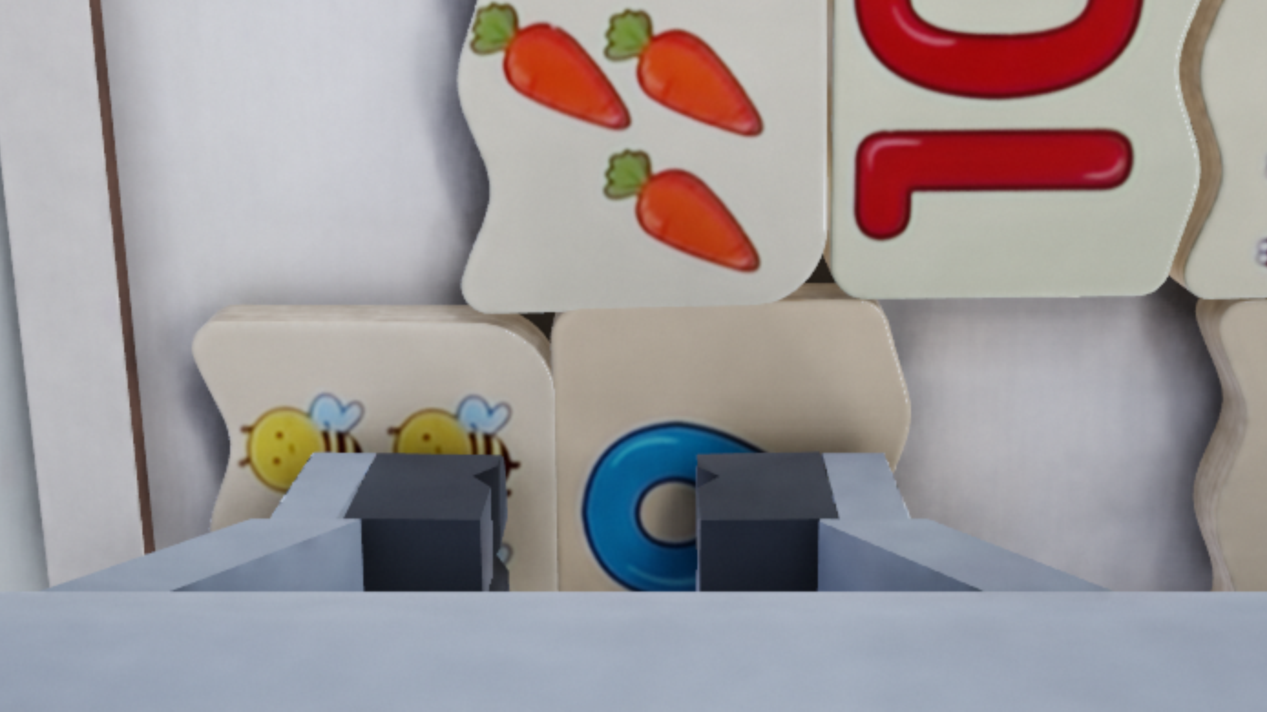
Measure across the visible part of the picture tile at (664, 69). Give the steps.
Actual size ~ 2.8 cm
Edges: (458, 77), (826, 64)
Size in pixels = sqrt((826 - 458)**2 + (77 - 64)**2) = 368 px
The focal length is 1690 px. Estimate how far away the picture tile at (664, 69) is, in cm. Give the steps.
Distance from the camera = focal length * actual size / size in pixels = 1690 * 2.8 / 368 = 12.9 cm
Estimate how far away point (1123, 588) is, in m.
0.14
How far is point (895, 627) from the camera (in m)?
0.07
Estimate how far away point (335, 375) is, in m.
0.13
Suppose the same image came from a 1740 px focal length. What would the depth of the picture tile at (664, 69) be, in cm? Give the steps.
Distance from the camera = focal length * actual size / size in pixels = 1740 * 2.8 / 368 = 13.2 cm
